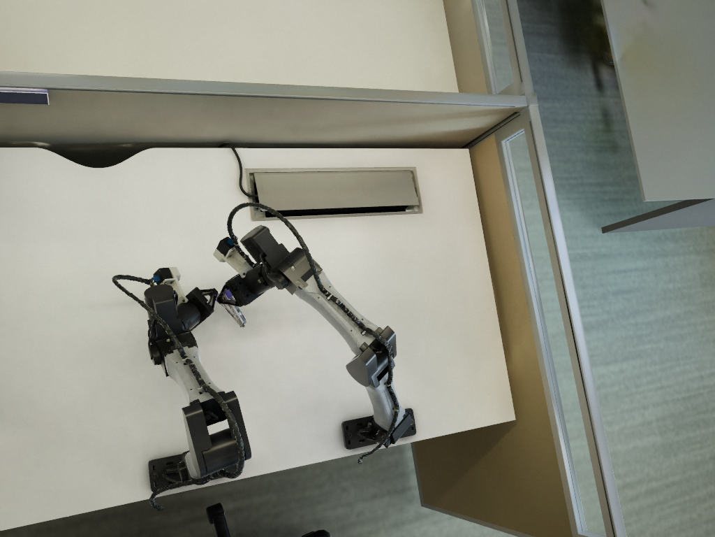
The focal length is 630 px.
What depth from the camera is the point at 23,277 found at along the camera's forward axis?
136.1 centimetres

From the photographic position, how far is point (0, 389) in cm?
130.6

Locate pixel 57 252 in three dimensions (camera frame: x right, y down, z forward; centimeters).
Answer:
(-66.4, -3.6, 139.7)

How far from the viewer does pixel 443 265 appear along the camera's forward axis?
1785 millimetres

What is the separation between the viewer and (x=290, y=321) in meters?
1.578

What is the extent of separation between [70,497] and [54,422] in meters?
0.159

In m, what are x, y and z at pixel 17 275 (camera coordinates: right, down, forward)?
(-0.731, 0.016, 1.357)

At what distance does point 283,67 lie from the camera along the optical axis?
1701 millimetres

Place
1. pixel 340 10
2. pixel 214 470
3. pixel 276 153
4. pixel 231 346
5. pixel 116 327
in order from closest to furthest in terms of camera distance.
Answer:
pixel 214 470
pixel 116 327
pixel 231 346
pixel 276 153
pixel 340 10

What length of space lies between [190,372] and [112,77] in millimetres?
600

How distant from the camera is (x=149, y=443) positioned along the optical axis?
140.0cm

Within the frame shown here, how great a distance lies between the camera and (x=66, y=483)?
1.322 meters

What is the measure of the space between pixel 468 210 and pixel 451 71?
0.435 m

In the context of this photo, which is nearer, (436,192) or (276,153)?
(276,153)

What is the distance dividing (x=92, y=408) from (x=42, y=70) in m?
0.778

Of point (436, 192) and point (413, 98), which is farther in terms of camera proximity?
point (436, 192)

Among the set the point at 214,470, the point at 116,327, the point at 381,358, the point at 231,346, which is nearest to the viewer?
the point at 214,470

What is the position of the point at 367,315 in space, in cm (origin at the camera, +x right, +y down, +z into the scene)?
(2.7, 12.4, 166.4)

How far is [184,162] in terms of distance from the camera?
1.546 meters

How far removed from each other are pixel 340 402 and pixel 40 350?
2.293 feet

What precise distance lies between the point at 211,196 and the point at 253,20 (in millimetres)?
512

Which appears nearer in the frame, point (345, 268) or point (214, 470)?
point (214, 470)

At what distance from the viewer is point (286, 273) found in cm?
123.4
